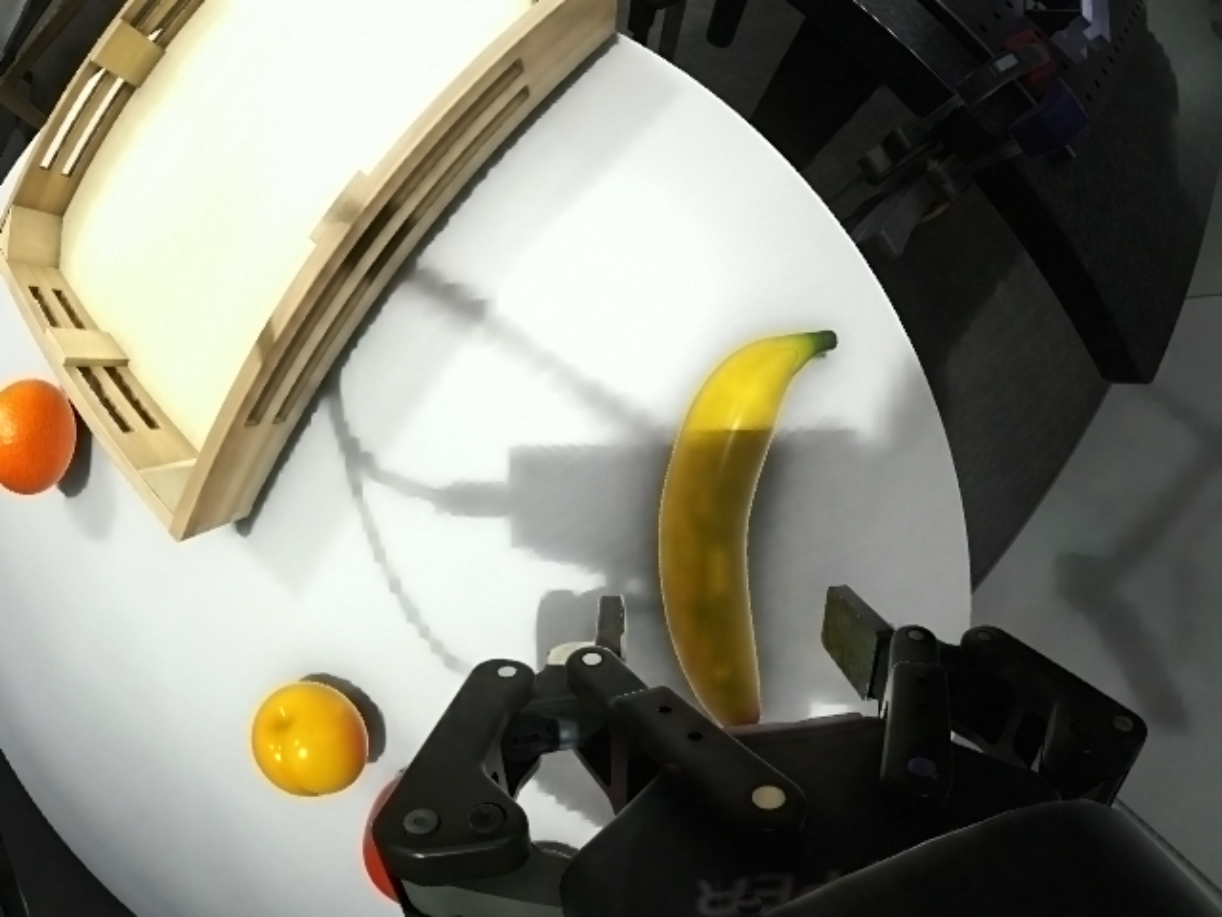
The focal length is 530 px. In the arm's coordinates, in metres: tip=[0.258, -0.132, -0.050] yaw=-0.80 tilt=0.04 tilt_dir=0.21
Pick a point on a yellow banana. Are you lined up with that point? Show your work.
Yellow banana: at (711, 524)
Where the gripper would land: (710, 584)
Gap right in the image ≈ 0.000 m
Gap up in the image ≈ 0.023 m
Image right, in the arm's axes = (cos(yaw), sin(yaw)) = (cos(-0.80), sin(-0.80)) = (0.697, -0.717)
Image up, in the arm's axes = (-sin(yaw), cos(yaw)) = (0.717, 0.697)
Move = gap right × image right + gap up × image up = 0.000 × (0.697, -0.717) + 0.023 × (0.717, 0.697) = (0.016, 0.016) m
New position = tip + move = (0.258, -0.132) + (0.016, 0.016) = (0.274, -0.116) m
Length of the move = √(0.016² + 0.016²) = 0.023 m
Lined up (within 0.02 m)? 0.023 ≥ 0.02, so no
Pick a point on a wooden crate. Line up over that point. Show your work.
Wooden crate: at (241, 146)
Where the gripper would land: (710, 584)
Gap right in the image ≈ -0.228 m
Gap up in the image ≈ 0.209 m
Image right, in the arm's axes = (cos(yaw), sin(yaw)) = (cos(-0.80), sin(-0.80)) = (0.697, -0.717)
Image up, in the arm's axes = (-sin(yaw), cos(yaw)) = (0.717, 0.697)
Move = gap right × image right + gap up × image up = -0.228 × (0.697, -0.717) + 0.209 × (0.717, 0.697) = (-0.009, 0.309) m
New position = tip + move = (0.258, -0.132) + (-0.009, 0.309) = (0.249, 0.177) m
Length of the move = √((-0.009)² + 0.309²) = 0.309 m
Lined up before moving (within 0.02 m)? 0.309 ≥ 0.02, so no
